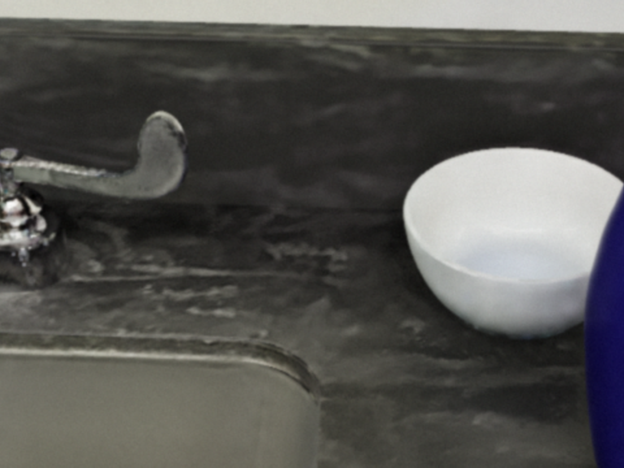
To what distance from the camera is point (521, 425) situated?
89.0cm

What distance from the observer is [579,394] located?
909 millimetres

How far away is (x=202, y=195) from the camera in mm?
1036

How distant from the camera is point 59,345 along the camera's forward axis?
947 millimetres

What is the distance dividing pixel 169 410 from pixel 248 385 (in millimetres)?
45

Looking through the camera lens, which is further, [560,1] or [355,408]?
[560,1]

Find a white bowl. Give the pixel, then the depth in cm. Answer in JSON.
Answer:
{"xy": [477, 260], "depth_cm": 98.6}

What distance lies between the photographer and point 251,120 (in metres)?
1.01

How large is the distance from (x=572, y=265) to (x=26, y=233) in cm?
27.8

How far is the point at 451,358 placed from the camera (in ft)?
3.05

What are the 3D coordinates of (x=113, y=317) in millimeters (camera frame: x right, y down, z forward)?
(-99, 42, 954)

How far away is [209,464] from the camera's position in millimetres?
990

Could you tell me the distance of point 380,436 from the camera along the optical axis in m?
0.88

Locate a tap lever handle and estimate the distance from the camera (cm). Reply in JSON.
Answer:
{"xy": [146, 177], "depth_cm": 92.4}

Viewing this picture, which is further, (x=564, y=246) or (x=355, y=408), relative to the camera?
(x=564, y=246)

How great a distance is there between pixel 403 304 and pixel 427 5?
15.4cm

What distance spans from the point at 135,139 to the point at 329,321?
0.15 meters

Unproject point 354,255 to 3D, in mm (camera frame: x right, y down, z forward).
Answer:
(22, 11, 1001)
